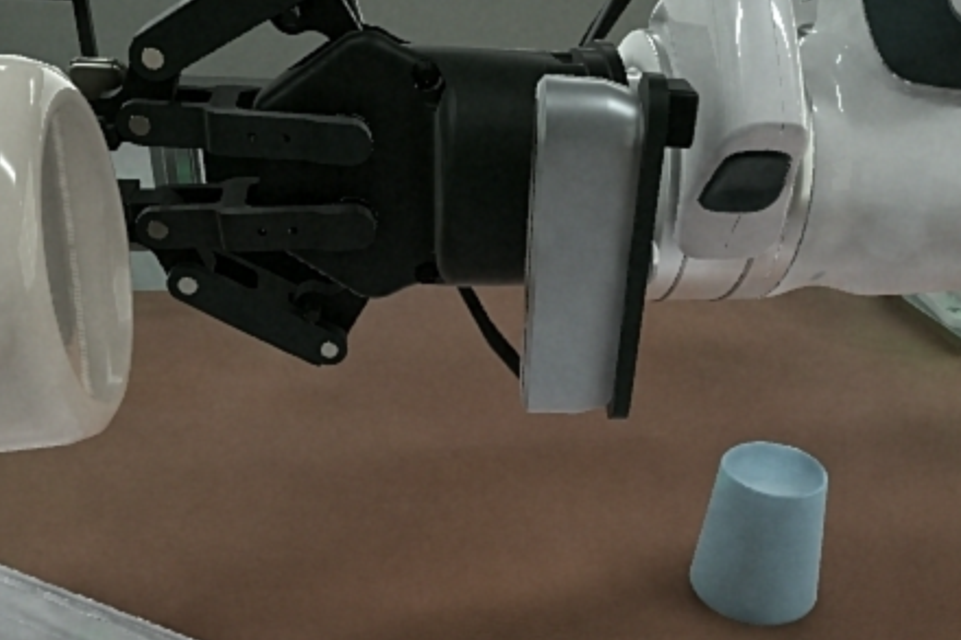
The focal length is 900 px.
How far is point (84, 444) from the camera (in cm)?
61.9
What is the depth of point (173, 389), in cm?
69.7
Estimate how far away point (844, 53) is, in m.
0.281
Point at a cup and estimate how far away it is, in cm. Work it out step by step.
Pixel: (780, 553)
Opposite edges: (749, 622), (768, 443)
Apparent size = √((768 − 749)² + (622 − 443)²) = 180 px
Real size ≈ 10.2 cm
Depth = focal length × real size / apparent size = 900 × 10.2 / 180 = 51.0 cm
